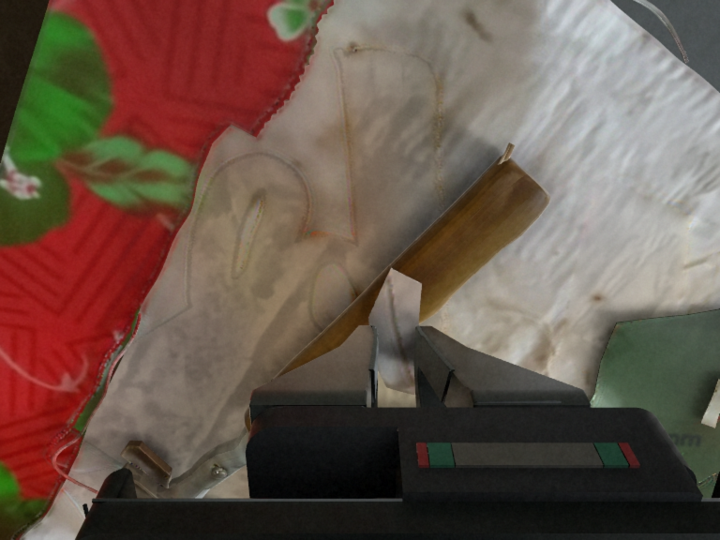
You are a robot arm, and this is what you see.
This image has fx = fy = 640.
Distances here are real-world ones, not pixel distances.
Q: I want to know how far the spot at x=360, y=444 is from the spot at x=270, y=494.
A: about 1.9cm
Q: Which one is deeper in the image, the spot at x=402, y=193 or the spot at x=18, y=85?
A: the spot at x=18, y=85
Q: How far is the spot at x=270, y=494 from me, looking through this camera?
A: about 11.1cm
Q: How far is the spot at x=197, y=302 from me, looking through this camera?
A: about 25.8cm
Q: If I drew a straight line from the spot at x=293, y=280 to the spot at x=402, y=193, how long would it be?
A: about 5.5cm
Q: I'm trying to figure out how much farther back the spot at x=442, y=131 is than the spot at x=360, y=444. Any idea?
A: about 12.1cm
